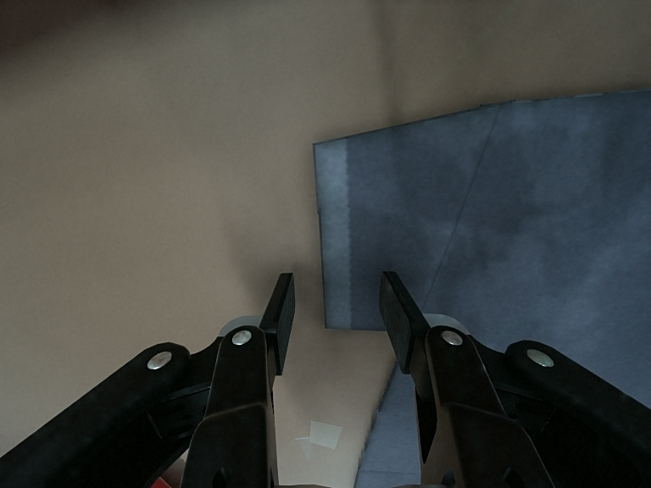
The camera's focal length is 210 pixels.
### The spot at pixel column 538, row 324 or the spot at pixel column 251, row 97: which one is farther away from the camera?
spot at pixel column 538, row 324

### Looking at this photo, what's the depth of the spot at pixel column 640, row 242? Use cm. No need to be exact. Just the number.
10

### please estimate depth for the spot at pixel column 52, row 209
Use cm. No need to be exact. Just the number.
10

### How far does the spot at pixel column 340, row 318 lie from the point of view of this shot? Use cm. No need to be exact. Just the number.
12

